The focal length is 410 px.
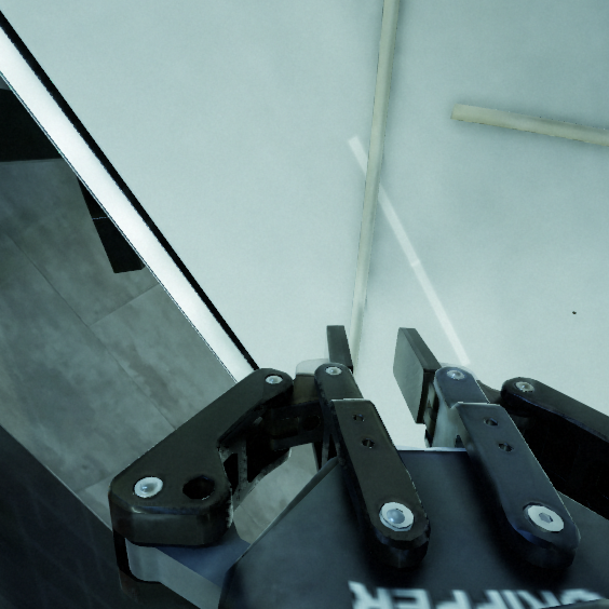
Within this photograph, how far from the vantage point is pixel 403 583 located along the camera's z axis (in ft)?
0.213

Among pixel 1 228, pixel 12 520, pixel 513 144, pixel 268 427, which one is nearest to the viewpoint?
pixel 268 427

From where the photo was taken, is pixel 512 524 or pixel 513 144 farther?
pixel 513 144

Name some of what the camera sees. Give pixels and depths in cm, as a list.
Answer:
- stir stick (388,66): 17.6 cm

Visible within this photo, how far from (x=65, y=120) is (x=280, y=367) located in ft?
0.619

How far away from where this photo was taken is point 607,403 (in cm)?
24.5

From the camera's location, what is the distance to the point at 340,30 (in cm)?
17.4

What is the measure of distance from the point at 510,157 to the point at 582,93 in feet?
0.125

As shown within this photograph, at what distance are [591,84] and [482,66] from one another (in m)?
0.050

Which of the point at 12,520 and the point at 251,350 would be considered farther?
the point at 12,520

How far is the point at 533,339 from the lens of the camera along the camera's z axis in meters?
0.229

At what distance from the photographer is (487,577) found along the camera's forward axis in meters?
0.067

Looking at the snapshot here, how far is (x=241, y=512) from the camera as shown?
1.422 meters

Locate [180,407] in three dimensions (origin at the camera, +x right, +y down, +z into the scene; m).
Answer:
(-0.387, 0.322, 1.259)

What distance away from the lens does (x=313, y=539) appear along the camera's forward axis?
7.2cm

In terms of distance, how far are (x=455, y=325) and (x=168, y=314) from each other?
1032 mm

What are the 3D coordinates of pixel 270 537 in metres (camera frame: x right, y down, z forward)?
(-0.006, 0.042, 0.072)

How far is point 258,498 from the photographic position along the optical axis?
1399mm
